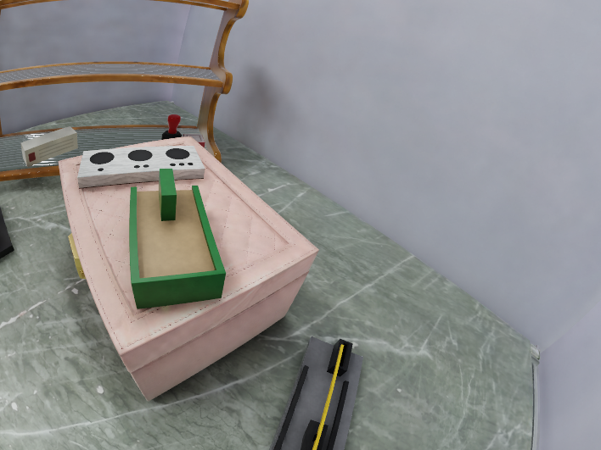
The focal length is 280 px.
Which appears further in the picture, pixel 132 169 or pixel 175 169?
pixel 175 169

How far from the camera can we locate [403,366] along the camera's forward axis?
0.933 feet

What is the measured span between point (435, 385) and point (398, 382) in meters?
0.057

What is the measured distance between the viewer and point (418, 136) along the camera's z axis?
415mm

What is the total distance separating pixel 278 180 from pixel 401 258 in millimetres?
273

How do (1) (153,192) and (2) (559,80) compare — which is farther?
(2) (559,80)

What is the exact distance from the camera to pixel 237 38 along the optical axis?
0.530m

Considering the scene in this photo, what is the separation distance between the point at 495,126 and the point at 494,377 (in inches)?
15.18

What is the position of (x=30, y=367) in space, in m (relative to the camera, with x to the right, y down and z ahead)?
(-0.245, 0.128, 0.139)

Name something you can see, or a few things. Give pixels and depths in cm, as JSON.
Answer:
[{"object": "case", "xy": [142, 294], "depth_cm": 13.1}, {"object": "shelf rack", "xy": [9, 153], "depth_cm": 28.0}, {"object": "small white carton", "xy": [61, 139], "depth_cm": 31.8}, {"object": "white rectangular block", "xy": [93, 164], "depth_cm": 20.1}]

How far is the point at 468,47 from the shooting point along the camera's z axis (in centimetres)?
31.3

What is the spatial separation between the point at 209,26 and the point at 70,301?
68.5 cm

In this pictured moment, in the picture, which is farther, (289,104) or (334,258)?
(289,104)

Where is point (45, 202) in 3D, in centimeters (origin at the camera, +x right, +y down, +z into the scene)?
(-37.3, -3.4, 28.2)

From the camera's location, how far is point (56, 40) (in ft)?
1.141

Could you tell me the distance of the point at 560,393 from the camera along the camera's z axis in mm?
269

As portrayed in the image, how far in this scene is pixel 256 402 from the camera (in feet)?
0.689

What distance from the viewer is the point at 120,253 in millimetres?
161
